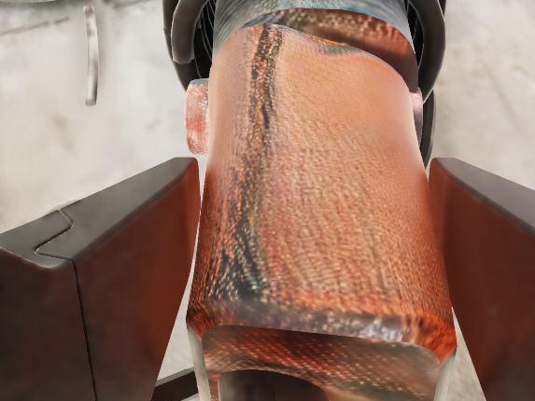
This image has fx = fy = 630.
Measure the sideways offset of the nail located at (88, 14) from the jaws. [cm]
Left by 8.7 centimeters.

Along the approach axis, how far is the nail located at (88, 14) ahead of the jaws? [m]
0.157 meters.

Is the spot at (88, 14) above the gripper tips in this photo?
Yes.

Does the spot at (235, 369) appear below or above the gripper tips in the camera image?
Below.

